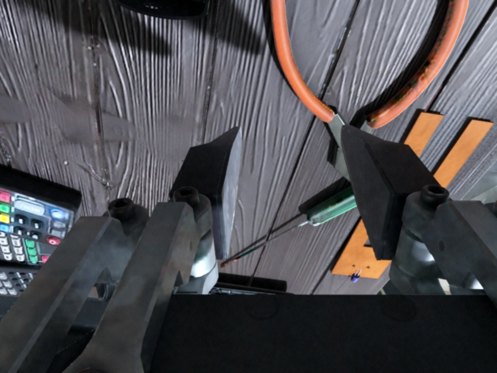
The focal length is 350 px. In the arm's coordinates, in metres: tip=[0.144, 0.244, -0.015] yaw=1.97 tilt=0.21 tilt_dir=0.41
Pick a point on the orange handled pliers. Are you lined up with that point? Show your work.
Orange handled pliers: at (372, 121)
Spot straight below the gripper: (286, 76)
Offset right in the picture ≈ 0.042 m
Offset up in the picture ≈ -0.021 m
Picture right, in the arm's axes = (cos(yaw), sin(yaw)) = (cos(1.97), sin(1.97)) = (-0.389, 0.921)
Picture up, in the arm's axes = (-sin(yaw), cos(yaw)) = (-0.921, -0.389)
Move = offset right · picture right + offset up · picture up = 0.042 · (-0.389, 0.921) + (-0.021) · (-0.921, -0.389) = (0.003, 0.047) m
Goal = tip + move = (0.144, 0.244) + (0.003, 0.047) = (0.147, 0.291) m
Distance to move = √(0.003² + 0.047²) = 0.047 m
Lined up (within 0.02 m)? 0.047 ≥ 0.02, so no
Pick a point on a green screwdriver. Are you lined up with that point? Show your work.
Green screwdriver: at (339, 204)
Spot straight below the gripper: (286, 76)
Offset right in the picture ≈ 0.033 m
Offset up in the picture ≈ -0.078 m
Picture right, in the arm's axes = (cos(yaw), sin(yaw)) = (cos(1.97), sin(1.97)) = (-0.389, 0.921)
Picture up, in the arm's axes = (-sin(yaw), cos(yaw)) = (-0.921, -0.389)
Move = offset right · picture right + offset up · picture up = 0.033 · (-0.389, 0.921) + (-0.078) · (-0.921, -0.389) = (0.059, 0.061) m
Goal = tip + move = (0.144, 0.244) + (0.059, 0.061) = (0.203, 0.305) m
Distance to move = √(0.059² + 0.061²) = 0.085 m
Lined up (within 0.02 m)? 0.085 ≥ 0.02, so no
